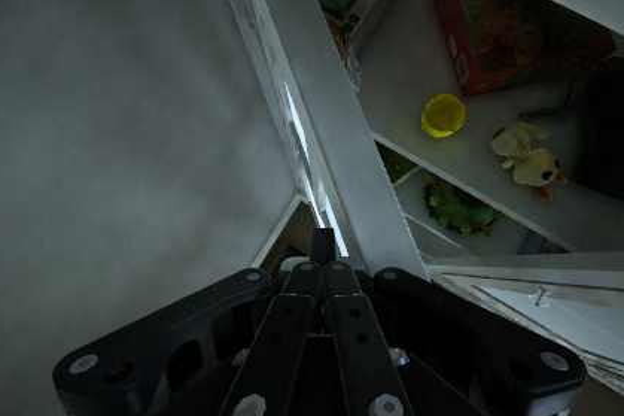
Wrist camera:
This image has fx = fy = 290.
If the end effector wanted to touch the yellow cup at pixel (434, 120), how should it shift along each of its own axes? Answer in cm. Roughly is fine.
Right by 16 centimeters, then up by 5 centimeters, then forward by 32 centimeters.

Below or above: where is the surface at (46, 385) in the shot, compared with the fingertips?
Below.

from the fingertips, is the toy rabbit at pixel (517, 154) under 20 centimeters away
No.

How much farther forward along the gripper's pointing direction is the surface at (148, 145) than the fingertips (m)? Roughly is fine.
0.16 meters.

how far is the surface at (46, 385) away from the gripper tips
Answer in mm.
442 millimeters.

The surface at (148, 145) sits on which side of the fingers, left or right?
Left.

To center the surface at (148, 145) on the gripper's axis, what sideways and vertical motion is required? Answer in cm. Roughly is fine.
Left by 18 centimeters, then up by 3 centimeters.

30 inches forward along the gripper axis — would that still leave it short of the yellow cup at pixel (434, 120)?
No.

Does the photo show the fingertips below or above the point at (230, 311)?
Above.

